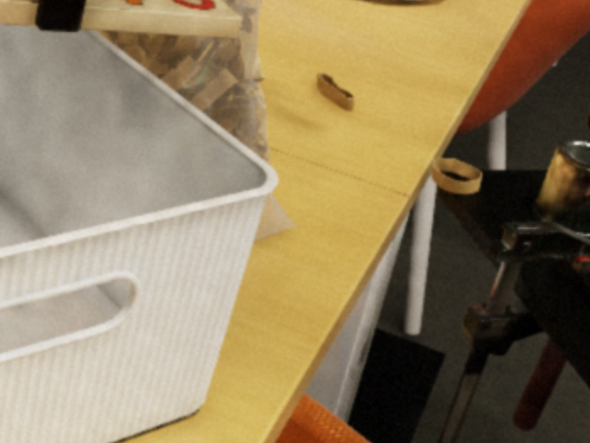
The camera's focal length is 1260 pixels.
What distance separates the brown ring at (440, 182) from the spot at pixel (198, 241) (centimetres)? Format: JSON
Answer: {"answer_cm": 44.4}
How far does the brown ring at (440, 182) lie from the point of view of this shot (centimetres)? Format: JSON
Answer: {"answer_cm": 106.0}
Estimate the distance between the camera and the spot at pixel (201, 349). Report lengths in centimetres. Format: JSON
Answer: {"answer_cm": 70.9}
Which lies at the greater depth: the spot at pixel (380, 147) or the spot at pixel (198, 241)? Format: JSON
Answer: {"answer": "spot at pixel (380, 147)"}
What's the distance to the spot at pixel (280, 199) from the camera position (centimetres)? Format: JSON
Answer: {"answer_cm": 99.1}
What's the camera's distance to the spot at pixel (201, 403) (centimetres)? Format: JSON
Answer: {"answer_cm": 74.4}
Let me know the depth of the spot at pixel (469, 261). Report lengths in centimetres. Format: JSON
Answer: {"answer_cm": 247.5}
